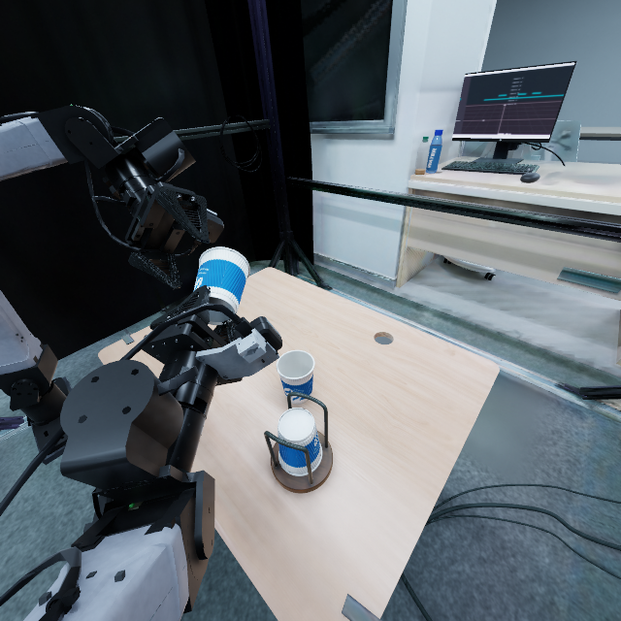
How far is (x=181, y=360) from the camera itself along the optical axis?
286mm

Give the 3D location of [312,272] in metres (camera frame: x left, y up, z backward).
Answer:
(-0.017, 0.270, -1.977)

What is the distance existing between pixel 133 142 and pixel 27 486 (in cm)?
138.4

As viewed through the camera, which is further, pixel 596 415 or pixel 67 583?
pixel 596 415

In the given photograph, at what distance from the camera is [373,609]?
0.341 meters

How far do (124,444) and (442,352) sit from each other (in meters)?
0.665

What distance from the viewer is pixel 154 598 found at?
0.149 m

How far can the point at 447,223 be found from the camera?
5.148 ft

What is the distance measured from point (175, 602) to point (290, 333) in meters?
0.607

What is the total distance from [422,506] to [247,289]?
748 millimetres

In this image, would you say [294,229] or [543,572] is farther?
[294,229]

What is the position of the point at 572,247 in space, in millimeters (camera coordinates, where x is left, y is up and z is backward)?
(-1173, 280, -1256)

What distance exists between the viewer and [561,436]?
3.544 ft

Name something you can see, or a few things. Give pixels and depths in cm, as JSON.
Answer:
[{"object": "paper cup", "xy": [216, 263], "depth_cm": 38.3}, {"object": "blue bottle", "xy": [435, 149], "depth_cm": 151.4}, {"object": "brown round cup holder", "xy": [318, 476], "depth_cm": 45.3}]

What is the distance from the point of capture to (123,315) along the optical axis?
5.805 ft

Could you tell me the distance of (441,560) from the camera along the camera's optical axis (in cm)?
81.7

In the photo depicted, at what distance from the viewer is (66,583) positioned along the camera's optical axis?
0.431ft

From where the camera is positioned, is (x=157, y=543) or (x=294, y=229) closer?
(x=157, y=543)
